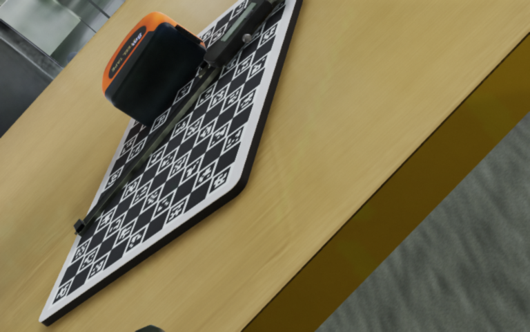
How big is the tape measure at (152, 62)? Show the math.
True span ~ 8.0 cm
Opposite edges: (116, 107), (182, 26)
Span in pixels = sqrt((182 - 116)**2 + (107 - 26)**2) = 104 px
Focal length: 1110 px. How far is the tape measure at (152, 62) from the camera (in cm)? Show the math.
Distance = focal length * true span / span in pixels = 1110 * 8.0 / 104 = 85.4 cm
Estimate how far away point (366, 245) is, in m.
0.52
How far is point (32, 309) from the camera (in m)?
0.80
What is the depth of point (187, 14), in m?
1.05
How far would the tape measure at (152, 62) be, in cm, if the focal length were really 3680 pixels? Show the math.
Distance = focal length * true span / span in pixels = 3680 * 8.0 / 104 = 283.1 cm
